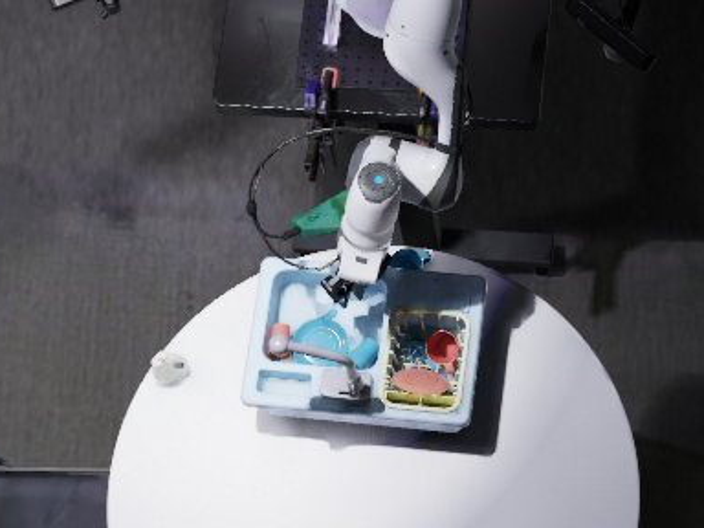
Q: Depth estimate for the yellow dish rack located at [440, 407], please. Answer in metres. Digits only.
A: 4.2
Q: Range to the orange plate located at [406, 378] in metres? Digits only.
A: 4.2
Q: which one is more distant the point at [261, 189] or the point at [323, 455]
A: point at [261, 189]
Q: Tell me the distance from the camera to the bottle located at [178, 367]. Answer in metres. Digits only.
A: 4.3
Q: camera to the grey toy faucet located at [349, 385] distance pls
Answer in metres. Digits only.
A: 4.2
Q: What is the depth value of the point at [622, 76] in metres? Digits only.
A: 5.6
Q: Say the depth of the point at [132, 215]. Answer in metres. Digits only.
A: 5.6
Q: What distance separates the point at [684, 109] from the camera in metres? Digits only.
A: 5.6
